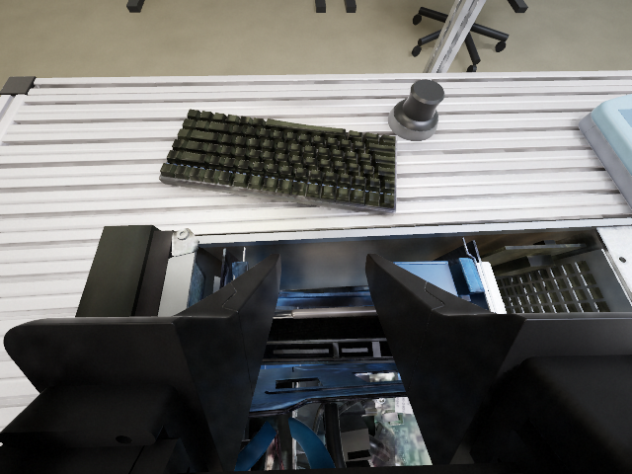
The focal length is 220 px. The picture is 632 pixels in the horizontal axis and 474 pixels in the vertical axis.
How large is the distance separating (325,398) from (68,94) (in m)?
0.567

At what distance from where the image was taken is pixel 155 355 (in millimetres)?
38

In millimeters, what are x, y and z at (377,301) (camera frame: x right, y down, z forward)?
(27, 28, 95)

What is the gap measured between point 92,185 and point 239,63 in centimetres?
149.6

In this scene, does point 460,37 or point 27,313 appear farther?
point 460,37

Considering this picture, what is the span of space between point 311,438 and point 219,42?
6.637ft

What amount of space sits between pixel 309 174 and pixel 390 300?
24.3 cm

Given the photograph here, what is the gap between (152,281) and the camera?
8.9 cm

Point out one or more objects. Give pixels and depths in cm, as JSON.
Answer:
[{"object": "black keyboard", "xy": [347, 173], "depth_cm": 29.5}]

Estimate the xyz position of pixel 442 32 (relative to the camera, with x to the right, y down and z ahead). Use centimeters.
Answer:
(20.8, -33.6, 36.4)

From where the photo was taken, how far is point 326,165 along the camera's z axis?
29.3 centimetres

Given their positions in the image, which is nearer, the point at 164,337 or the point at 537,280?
the point at 164,337

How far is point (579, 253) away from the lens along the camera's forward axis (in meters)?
0.113

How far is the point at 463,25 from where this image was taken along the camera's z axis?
0.345 meters

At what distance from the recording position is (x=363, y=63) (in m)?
1.423

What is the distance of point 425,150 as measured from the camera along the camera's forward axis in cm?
33.7

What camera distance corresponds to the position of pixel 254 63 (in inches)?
54.77
